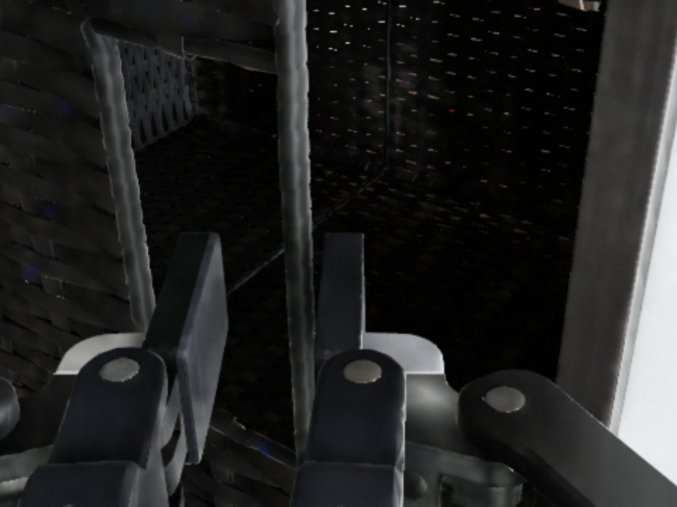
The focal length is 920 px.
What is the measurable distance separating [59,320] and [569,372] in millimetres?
129

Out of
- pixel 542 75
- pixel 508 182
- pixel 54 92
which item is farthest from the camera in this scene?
pixel 508 182

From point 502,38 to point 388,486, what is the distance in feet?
1.295

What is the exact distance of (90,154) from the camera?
177 mm

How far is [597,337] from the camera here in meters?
0.231

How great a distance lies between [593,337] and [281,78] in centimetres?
12.7

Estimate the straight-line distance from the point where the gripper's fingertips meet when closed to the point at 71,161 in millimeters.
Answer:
50

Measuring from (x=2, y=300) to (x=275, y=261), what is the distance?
0.788 feet

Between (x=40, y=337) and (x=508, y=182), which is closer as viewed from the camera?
(x=40, y=337)

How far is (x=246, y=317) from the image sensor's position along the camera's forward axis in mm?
419

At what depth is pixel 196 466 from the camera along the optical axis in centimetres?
20.8

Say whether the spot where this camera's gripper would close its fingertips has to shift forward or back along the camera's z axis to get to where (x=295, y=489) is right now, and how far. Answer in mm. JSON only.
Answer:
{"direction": "back", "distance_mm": 69}

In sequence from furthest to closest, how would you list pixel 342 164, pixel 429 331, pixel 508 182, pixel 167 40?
pixel 342 164
pixel 508 182
pixel 429 331
pixel 167 40

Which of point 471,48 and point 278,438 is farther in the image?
point 471,48

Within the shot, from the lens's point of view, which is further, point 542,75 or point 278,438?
point 542,75

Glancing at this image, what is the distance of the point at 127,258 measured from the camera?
0.187 m

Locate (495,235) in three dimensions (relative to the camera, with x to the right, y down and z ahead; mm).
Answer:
(81, -9, 474)

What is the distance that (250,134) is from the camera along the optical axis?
22.90 inches

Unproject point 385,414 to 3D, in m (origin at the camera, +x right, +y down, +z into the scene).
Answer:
(0.006, 0.020, 0.116)

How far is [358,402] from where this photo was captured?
0.387 feet

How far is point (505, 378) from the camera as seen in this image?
12.1 centimetres

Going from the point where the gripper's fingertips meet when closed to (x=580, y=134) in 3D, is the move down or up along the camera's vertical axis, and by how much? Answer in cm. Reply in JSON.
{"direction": "up", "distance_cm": 6.5}

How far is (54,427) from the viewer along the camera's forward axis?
12.3cm

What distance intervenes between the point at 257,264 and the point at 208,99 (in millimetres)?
181

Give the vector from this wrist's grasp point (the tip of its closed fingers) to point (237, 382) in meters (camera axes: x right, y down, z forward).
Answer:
(-0.030, 0.048, 0.212)

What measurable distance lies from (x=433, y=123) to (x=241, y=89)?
13.5cm

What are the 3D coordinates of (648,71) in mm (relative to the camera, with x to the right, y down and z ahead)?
(66, -39, 194)
